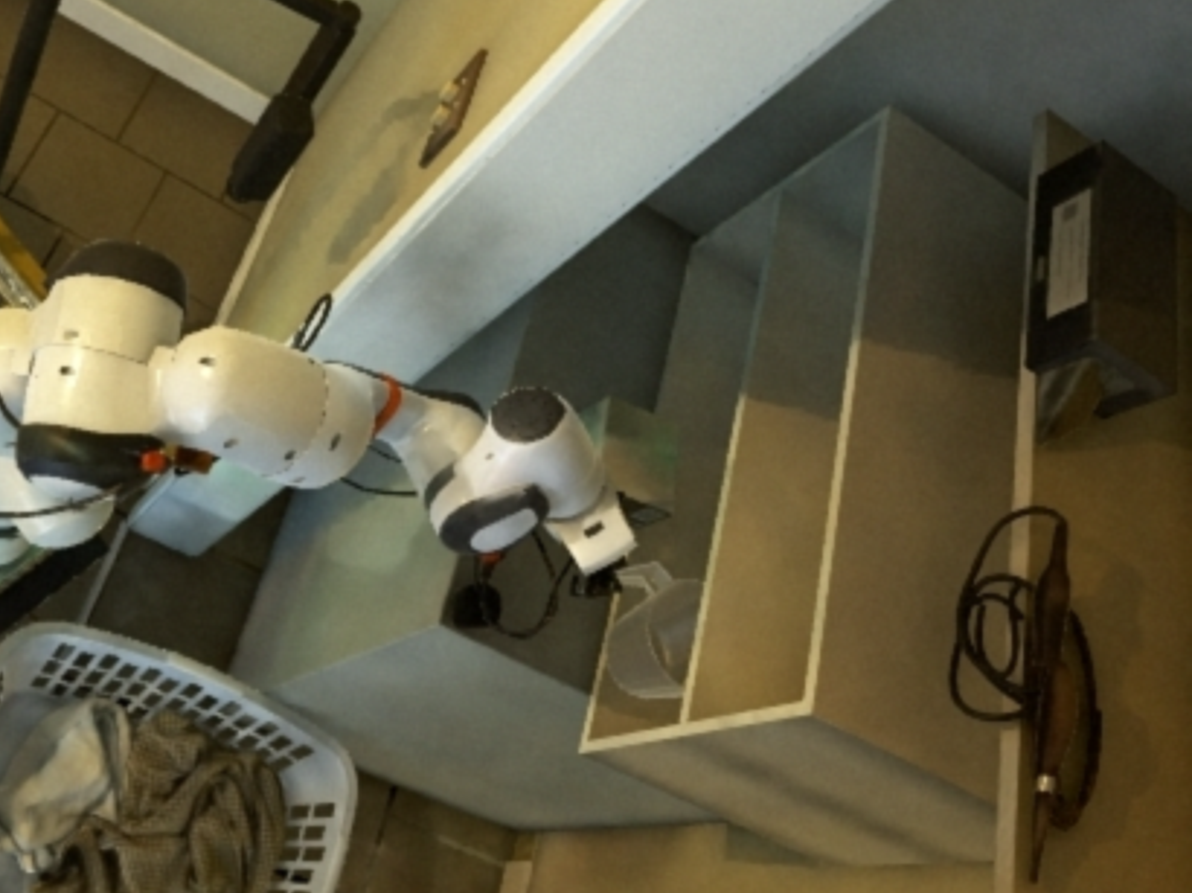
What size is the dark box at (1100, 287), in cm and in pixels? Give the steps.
Physical size ≈ 29.8 cm
Edge pixels: (1100, 139), (1100, 418)
Size in the image = 418 - 139 = 279 px
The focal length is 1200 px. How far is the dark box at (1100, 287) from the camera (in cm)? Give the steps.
Depth = focal length * physical size / size in the image = 1200 * 29.8 / 279 = 128.2 cm
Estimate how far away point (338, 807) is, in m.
1.83
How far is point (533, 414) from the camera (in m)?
1.14
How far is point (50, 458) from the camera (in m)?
0.92
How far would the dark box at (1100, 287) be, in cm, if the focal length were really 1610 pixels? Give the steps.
Depth = focal length * physical size / size in the image = 1610 * 29.8 / 279 = 172.0 cm
